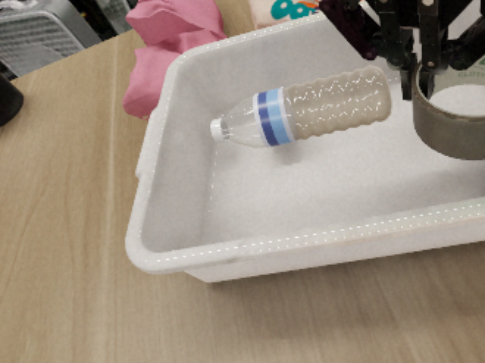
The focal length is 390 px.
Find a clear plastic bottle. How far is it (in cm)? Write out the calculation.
Pixel: (329, 108)
Edge pixels: (222, 131), (389, 90)
Size in the image = √((389 − 222)² + (131 − 90)²) = 172 px
Real size ≈ 18.3 cm
Distance from the camera = focal length × real size ÷ size in the image = 390 × 18.3 ÷ 172 = 41.5 cm
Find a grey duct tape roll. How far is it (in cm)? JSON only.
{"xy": [444, 134], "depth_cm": 27.6}
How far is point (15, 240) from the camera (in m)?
0.47
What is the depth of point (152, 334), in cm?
35.1
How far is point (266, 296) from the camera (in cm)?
34.4
